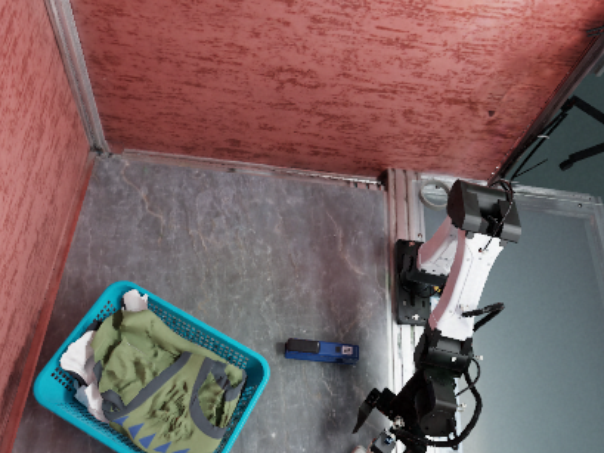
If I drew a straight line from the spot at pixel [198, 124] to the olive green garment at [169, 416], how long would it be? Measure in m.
0.67

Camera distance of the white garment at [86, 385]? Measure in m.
1.05

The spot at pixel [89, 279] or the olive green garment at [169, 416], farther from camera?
spot at pixel [89, 279]

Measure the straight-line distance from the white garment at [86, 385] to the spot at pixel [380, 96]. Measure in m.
0.82

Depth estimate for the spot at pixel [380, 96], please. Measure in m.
1.23

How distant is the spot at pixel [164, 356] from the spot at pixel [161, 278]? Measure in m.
0.20

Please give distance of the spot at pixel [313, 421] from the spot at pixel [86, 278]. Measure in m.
0.56

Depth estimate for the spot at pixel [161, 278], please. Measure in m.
1.23

